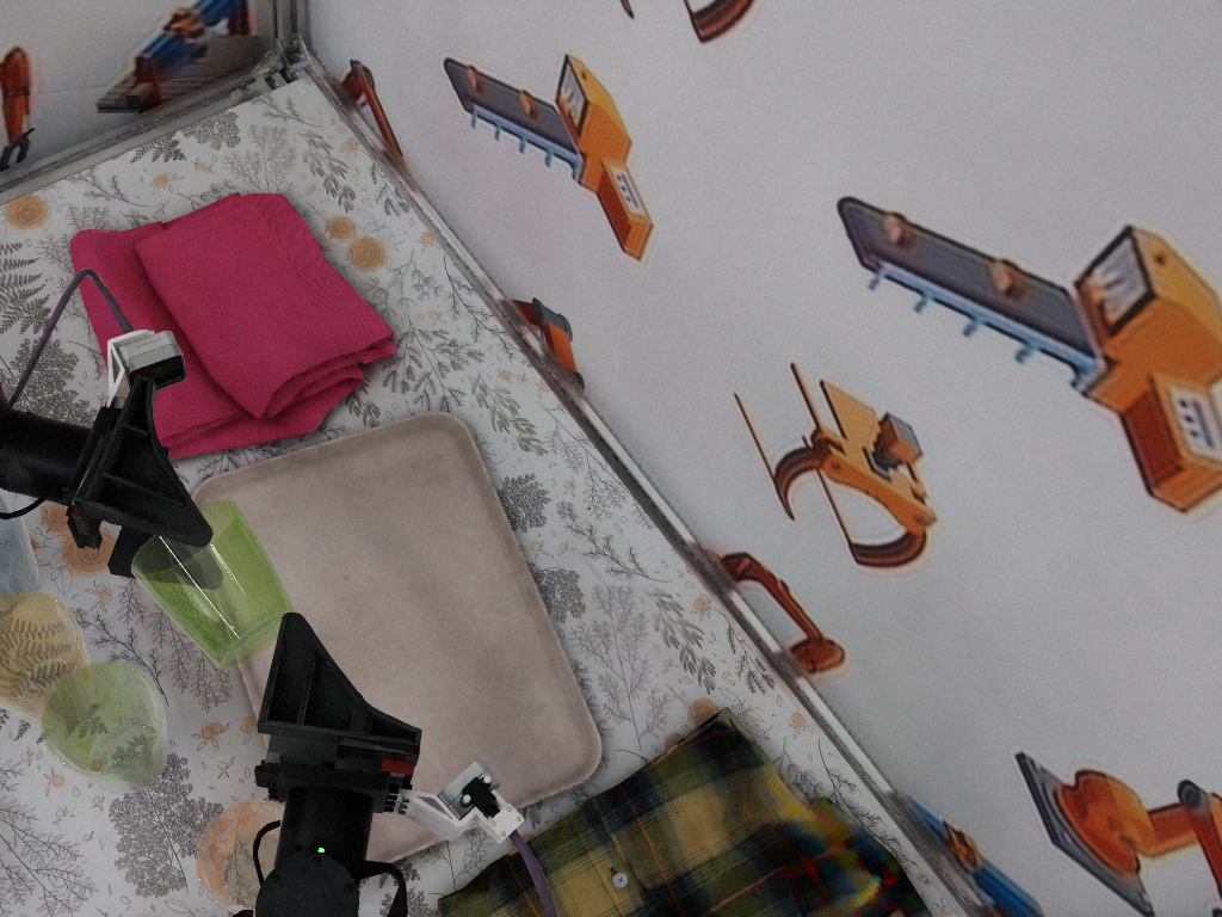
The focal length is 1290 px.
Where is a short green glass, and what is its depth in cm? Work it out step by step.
Pixel: (244, 589)
Opposite edges: (170, 617), (268, 555)
Span in pixels = sqrt((268 - 170)^2 + (617 - 555)^2) = 116 px
True span ≈ 7.5 cm
Distance = focal length * true span / span in pixels = 1290 * 7.5 / 116 = 83.4 cm
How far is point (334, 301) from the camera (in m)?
1.263
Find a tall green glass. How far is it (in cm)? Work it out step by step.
Pixel: (117, 728)
Opposite edges: (104, 661), (104, 787)
Span in pixels = 787 - 661 = 126 px
True span ≈ 9.9 cm
Distance = focal length * true span / span in pixels = 1290 * 9.9 / 126 = 101.4 cm
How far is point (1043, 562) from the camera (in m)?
0.863
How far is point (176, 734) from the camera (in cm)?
109.0
